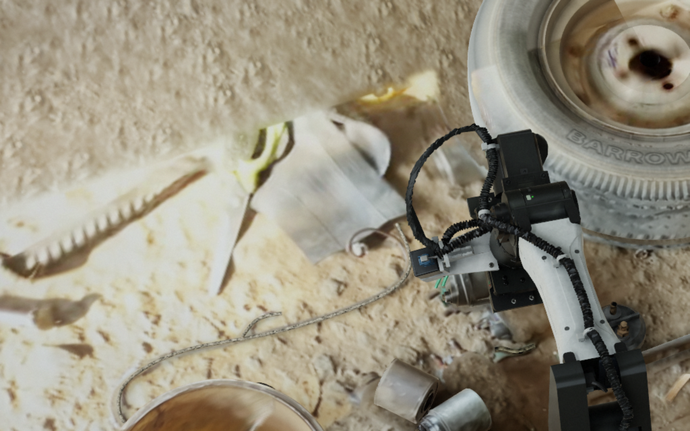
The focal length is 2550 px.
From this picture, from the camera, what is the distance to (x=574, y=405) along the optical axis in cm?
247.4

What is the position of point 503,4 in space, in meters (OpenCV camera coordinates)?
(0.186, -0.249, 3.001)

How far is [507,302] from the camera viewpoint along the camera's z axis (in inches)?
110.02

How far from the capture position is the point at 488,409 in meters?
2.802

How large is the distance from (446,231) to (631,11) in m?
0.450

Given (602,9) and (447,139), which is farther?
(602,9)

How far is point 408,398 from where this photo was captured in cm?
280.5

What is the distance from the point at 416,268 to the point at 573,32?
0.422m

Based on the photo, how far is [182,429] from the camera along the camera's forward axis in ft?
8.760

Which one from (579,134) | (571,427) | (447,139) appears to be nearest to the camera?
(571,427)

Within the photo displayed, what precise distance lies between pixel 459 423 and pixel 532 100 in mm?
394

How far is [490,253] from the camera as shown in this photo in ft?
9.116

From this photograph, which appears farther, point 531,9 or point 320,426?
point 531,9

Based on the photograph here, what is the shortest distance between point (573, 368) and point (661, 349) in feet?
1.388

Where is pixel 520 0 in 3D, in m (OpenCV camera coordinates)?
(0.207, -0.253, 3.001)

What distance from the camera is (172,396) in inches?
102.93

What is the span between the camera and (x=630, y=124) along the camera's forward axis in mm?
2958
